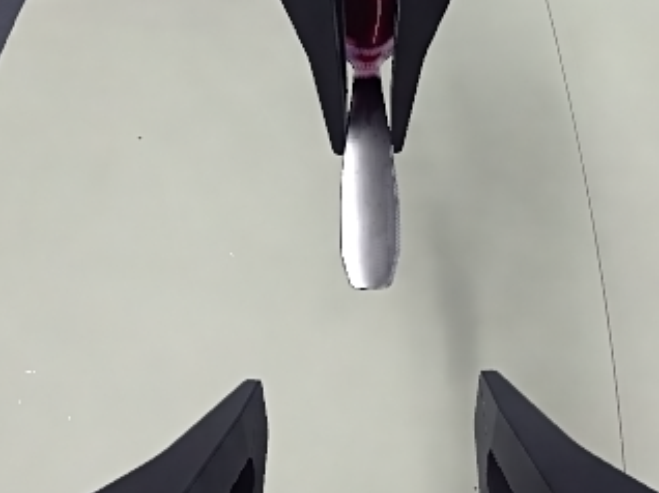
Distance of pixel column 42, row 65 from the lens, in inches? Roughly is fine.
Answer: 16 inches
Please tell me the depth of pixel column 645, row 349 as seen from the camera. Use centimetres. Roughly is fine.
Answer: 29 centimetres
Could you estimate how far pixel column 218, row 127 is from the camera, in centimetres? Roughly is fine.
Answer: 37 centimetres
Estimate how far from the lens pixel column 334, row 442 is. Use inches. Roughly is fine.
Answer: 11 inches
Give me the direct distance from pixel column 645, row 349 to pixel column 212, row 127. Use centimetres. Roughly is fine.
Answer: 28 centimetres
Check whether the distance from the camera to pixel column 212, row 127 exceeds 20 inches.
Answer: no
